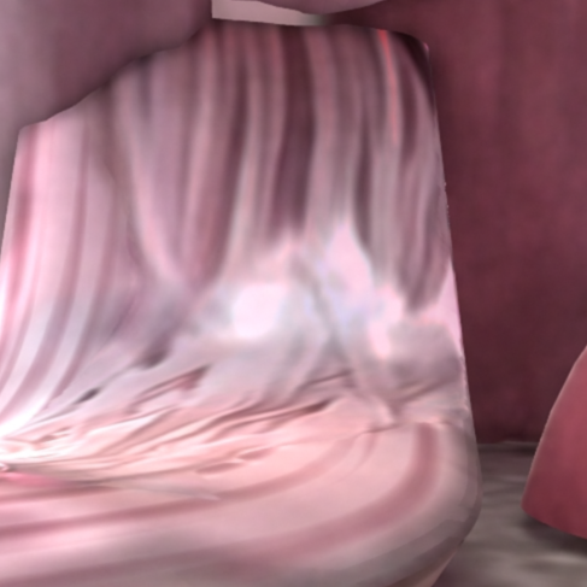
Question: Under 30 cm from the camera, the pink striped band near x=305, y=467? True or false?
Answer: True

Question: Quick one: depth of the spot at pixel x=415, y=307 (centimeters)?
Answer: 19.9 cm

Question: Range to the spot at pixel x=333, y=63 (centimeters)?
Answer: 23.5 cm

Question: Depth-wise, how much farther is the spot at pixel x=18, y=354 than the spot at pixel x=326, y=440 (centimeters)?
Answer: 4.1 cm

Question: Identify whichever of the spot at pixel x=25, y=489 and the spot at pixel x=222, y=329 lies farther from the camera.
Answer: The spot at pixel x=222, y=329

